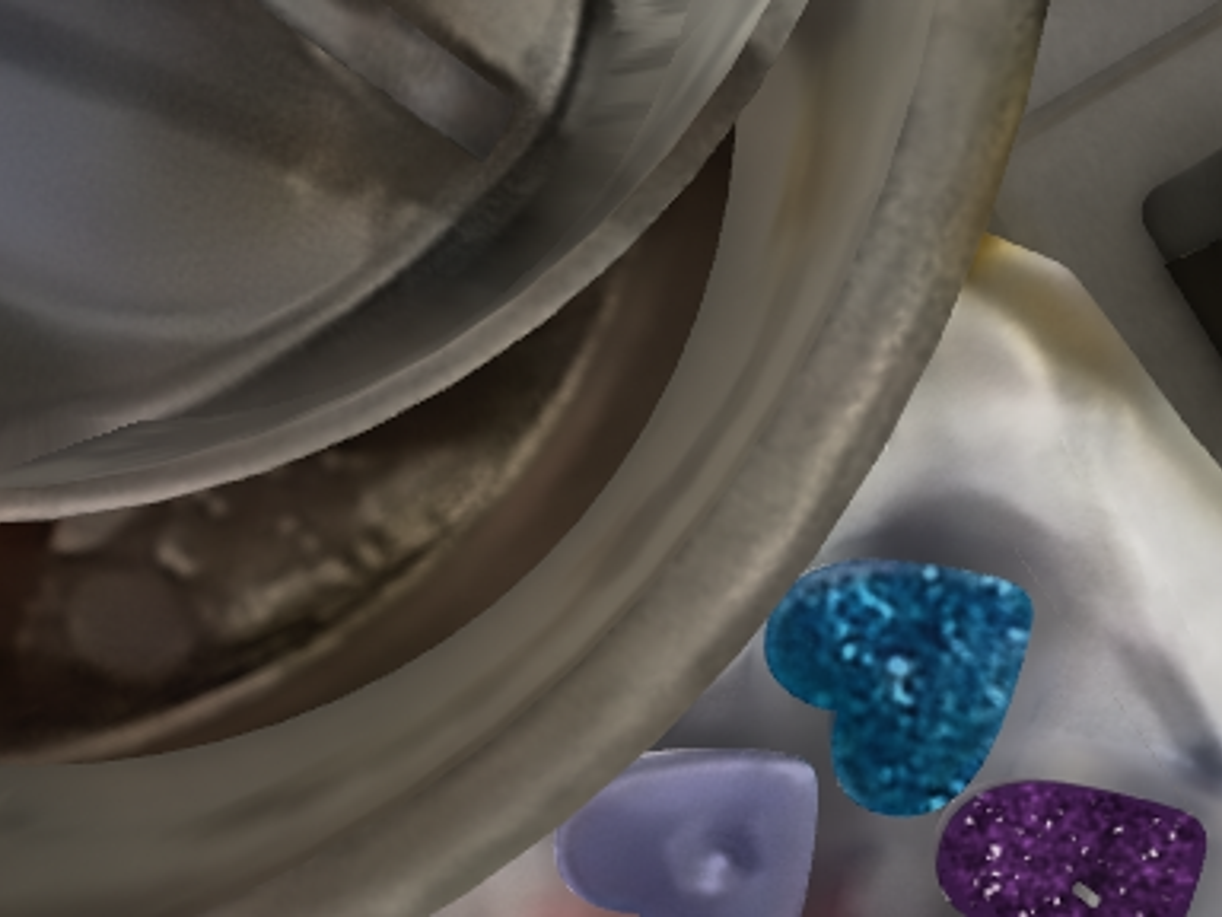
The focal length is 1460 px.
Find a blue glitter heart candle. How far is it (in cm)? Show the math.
Pixel: (902, 724)
Opposite edges: (854, 802), (914, 560)
Size in the image = √((914 - 854)² + (802 - 560)²) = 249 px
Actual size ≈ 3.5 cm
Depth = focal length × actual size / size in the image = 1460 × 3.5 / 249 = 20.5 cm
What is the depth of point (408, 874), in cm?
7.9
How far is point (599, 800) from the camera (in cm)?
20.5
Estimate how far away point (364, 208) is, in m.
0.14
